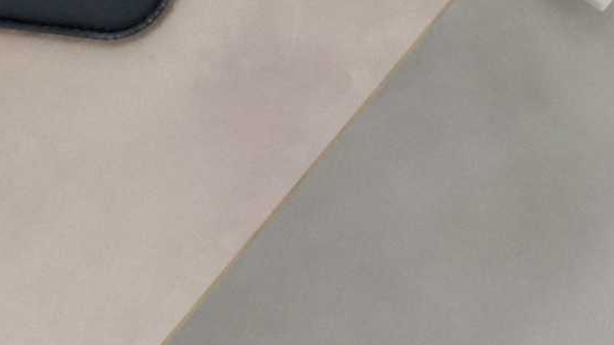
closer one? the spot at (84, 141) / the spot at (591, 140)
Answer in a sentence.
The spot at (84, 141) sits closer.
Now determine: the spot at (362, 101) or the spot at (416, 216), which is farther from the camera? Answer in a sentence.
The spot at (416, 216) lies farther out.
How far away from the viewer does the spot at (204, 211) sit (m)? Tell me briefly.
1.47 m from the camera.
Depth of the spot at (591, 49) minus depth of the spot at (61, 258) (m)? Answer in a sentence.
It's 0.91 m farther away.
For the log: distance between the spot at (591, 49) and the spot at (61, 258) (m)? Tell me briefly.
Estimated: 1.12 m.
